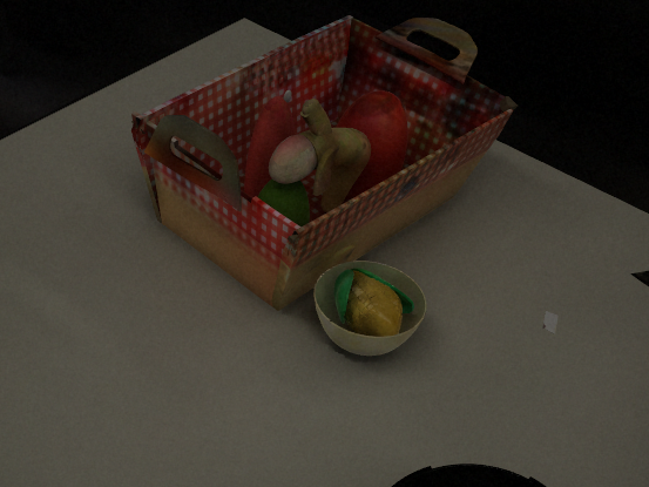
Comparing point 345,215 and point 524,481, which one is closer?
point 524,481

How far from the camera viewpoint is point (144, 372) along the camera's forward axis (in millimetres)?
824

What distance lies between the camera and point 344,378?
0.84 meters

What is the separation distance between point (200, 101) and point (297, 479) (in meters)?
0.32

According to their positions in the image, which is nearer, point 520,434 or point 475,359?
point 520,434

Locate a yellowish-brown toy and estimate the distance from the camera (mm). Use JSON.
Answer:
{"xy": [329, 146], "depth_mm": 874}

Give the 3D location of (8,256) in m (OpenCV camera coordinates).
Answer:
(-0.241, 0.010, 0.902)

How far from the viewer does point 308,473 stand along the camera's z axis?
770 mm

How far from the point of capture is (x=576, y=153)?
98.39 inches

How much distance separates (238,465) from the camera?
76.9 cm

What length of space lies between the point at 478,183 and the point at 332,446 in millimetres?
341

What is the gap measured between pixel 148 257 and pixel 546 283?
0.32 metres

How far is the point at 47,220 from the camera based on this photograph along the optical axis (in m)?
0.94

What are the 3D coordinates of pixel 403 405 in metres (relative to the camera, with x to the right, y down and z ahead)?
(0.055, 0.113, 0.826)

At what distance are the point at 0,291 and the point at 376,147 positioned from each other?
0.31 m

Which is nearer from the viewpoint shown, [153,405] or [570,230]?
[153,405]

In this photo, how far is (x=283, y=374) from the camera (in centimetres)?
83.6

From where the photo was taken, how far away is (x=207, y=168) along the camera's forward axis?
86.1 centimetres
